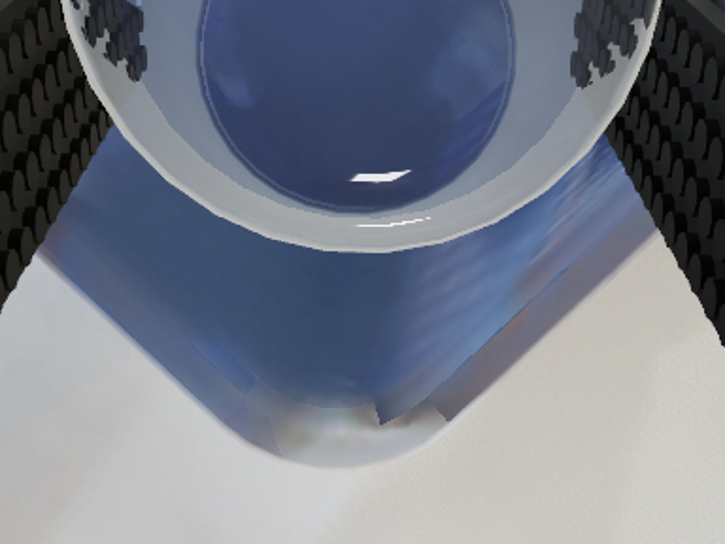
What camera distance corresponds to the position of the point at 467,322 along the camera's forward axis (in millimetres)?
248

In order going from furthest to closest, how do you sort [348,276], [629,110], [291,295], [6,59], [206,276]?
[348,276] → [291,295] → [206,276] → [629,110] → [6,59]

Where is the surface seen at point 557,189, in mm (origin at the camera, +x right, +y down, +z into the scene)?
(49, -20, 264)

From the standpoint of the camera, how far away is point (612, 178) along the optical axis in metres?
0.247

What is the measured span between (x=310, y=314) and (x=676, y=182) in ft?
0.676

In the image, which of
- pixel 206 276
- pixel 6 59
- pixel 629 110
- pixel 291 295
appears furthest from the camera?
pixel 291 295

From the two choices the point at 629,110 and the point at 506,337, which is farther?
the point at 506,337

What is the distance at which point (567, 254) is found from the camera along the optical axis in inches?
9.48

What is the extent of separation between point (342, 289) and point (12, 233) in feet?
0.731

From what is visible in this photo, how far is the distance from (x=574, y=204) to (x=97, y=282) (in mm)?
112

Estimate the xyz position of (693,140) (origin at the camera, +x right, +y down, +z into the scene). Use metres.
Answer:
(0.026, -0.010, 0.084)

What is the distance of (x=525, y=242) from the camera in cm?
25.6

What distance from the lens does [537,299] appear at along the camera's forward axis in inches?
9.46

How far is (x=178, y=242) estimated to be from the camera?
26.3 cm

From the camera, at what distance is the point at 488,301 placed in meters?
0.248

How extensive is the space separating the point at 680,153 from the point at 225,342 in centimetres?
17.1

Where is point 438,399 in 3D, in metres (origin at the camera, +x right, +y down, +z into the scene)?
(0.018, 0.029, 0.243)

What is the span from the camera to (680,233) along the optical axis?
0.280ft

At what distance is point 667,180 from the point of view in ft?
0.304

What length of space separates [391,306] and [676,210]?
19.8 centimetres

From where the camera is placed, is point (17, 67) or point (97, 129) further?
point (97, 129)

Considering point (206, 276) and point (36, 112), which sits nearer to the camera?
point (36, 112)
